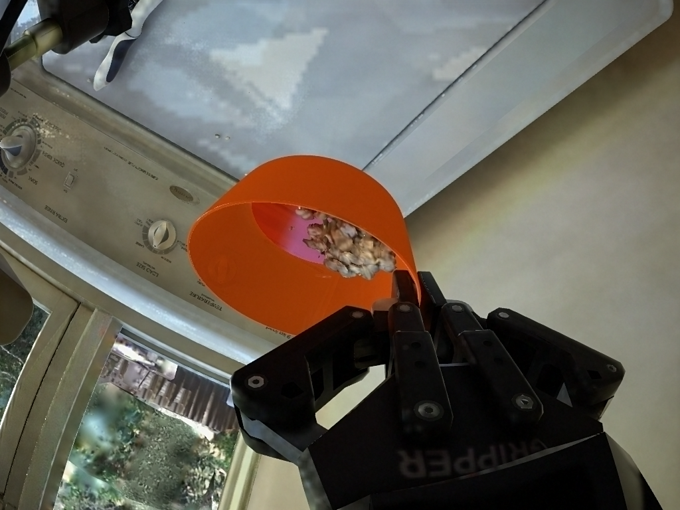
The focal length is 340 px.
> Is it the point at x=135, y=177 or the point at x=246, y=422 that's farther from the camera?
point at x=135, y=177
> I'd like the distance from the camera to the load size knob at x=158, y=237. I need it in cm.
38.3
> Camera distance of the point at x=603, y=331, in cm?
19.2
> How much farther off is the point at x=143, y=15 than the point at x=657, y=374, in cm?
9.4
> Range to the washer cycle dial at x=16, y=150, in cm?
30.3
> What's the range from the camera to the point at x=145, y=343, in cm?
59.9
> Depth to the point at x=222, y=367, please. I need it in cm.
62.7
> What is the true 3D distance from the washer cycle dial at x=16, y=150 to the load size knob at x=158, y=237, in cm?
27.6
